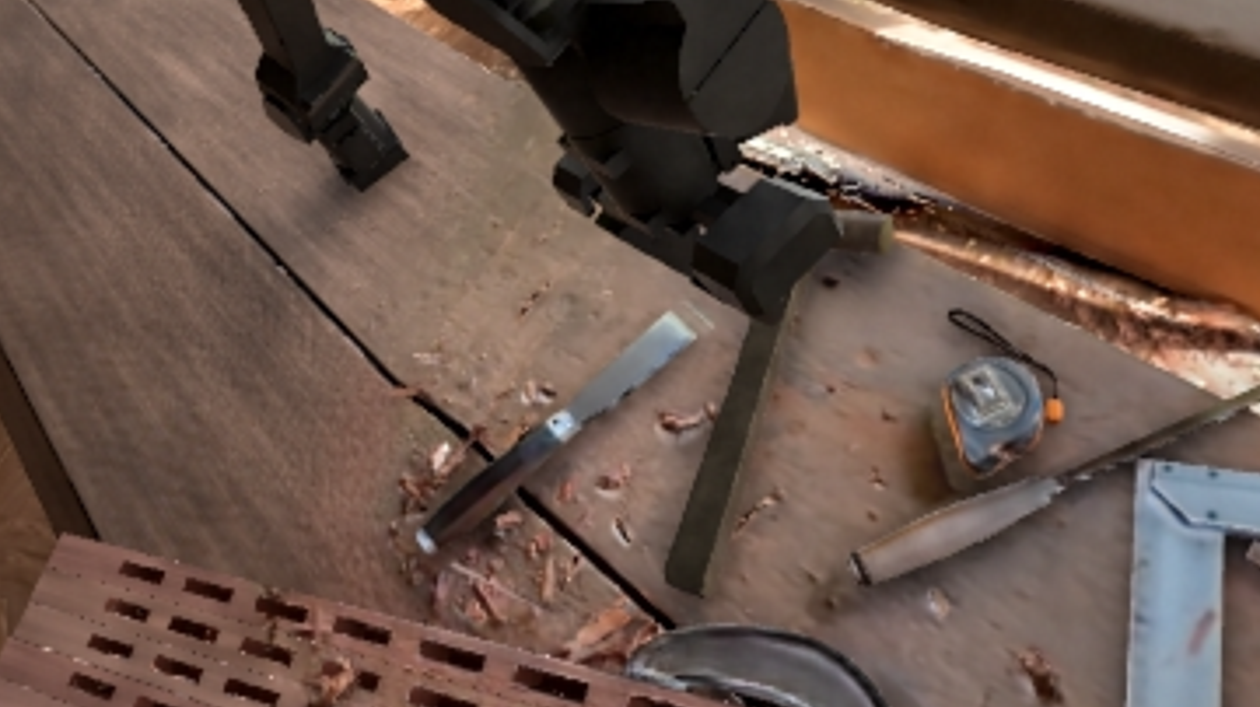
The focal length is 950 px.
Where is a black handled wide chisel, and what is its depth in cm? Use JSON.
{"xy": [495, 477], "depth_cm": 66.4}
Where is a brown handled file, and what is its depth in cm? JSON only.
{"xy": [953, 537], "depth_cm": 53.2}
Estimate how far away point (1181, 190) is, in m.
1.076
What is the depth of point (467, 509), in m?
0.660
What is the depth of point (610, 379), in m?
0.683
